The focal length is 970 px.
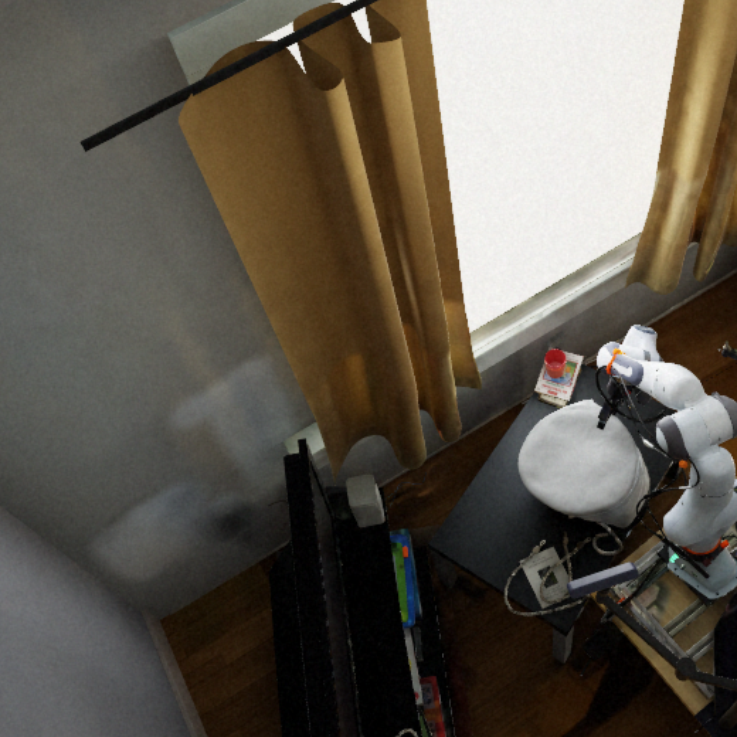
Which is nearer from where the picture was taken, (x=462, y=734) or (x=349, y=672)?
(x=349, y=672)

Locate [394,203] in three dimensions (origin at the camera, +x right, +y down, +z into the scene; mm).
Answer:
(60, -380, 2219)

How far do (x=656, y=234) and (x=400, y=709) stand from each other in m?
1.745

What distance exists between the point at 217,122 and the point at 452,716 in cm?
247.9

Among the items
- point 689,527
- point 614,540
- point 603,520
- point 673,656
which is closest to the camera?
point 673,656

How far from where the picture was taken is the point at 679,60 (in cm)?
254.0

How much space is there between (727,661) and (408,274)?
4.690 ft

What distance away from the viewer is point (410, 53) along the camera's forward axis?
201.2cm

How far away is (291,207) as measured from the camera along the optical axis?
2220mm

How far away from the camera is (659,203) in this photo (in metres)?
3.077

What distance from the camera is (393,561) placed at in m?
3.285

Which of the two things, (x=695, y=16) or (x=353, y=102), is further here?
(x=695, y=16)

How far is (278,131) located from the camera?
6.610 ft

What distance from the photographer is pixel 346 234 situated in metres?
2.231

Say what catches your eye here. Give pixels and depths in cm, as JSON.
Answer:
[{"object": "white book", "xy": [557, 384], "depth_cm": 356.6}, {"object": "fabric container", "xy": [586, 475], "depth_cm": 295.0}, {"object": "white box", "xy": [363, 492], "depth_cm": 319.6}, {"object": "television", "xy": [333, 730], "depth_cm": 239.4}]

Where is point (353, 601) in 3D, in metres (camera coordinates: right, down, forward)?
(-0.049, 0.775, 3.240)

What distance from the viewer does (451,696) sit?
11.711ft

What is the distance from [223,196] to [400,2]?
52.3 cm
